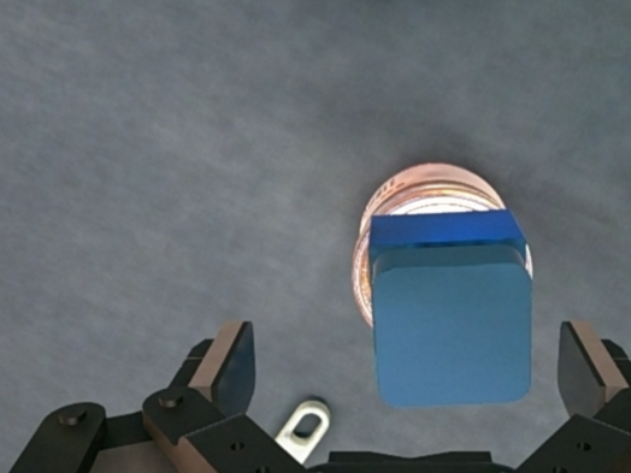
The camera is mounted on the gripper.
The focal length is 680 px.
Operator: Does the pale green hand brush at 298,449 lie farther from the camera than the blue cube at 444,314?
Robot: yes
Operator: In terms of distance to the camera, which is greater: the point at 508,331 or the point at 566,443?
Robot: the point at 508,331
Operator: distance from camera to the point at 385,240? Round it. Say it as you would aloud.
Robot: twenty-seven centimetres
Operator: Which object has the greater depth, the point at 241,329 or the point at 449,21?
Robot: the point at 449,21
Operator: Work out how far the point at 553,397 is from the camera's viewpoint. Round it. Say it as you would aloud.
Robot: forty centimetres
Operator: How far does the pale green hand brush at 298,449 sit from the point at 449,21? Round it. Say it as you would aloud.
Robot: twenty-six centimetres
